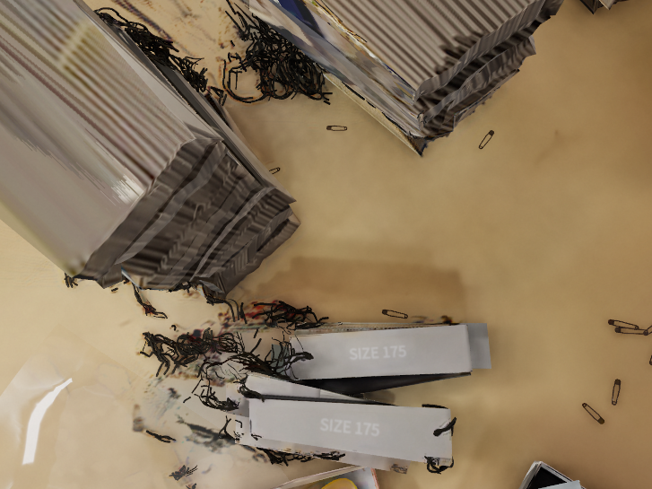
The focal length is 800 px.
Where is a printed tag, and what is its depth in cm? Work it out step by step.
Position in the image: (314, 423)
Opposite edges: (249, 430), (451, 441)
Apparent size = sqrt((451 - 249)^2 + (441 - 430)^2) = 202 px
Physical size: about 13.5 cm
Depth = focal length * physical size / apparent size = 800 * 13.5 / 202 = 53.5 cm
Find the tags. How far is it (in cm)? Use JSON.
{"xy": [263, 369], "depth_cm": 56.3}
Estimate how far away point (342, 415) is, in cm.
53.5
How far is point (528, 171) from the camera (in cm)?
63.8
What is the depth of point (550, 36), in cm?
66.6
